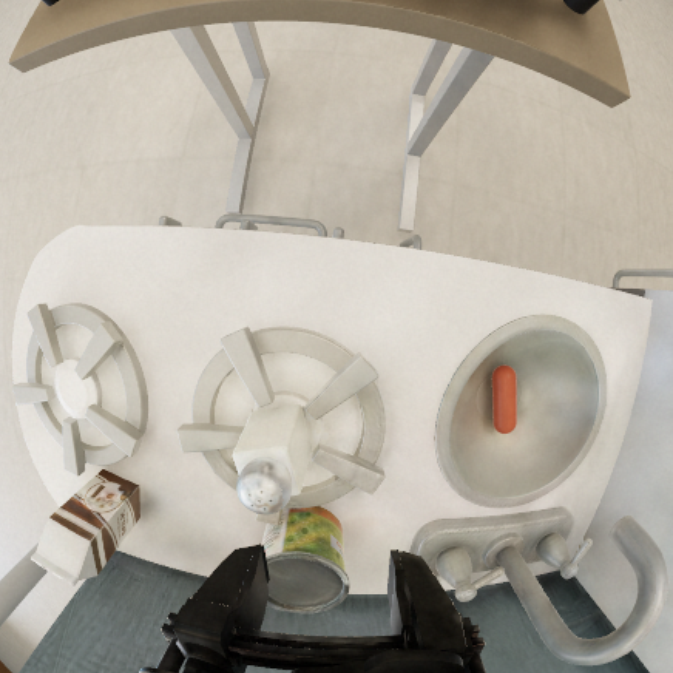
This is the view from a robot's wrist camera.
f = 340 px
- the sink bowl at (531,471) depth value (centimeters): 25.6
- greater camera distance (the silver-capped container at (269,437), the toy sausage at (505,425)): toy sausage
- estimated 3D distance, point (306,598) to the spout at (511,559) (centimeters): 16.1
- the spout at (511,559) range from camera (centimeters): 20.8
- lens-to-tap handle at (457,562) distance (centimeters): 21.0
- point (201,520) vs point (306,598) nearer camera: point (306,598)
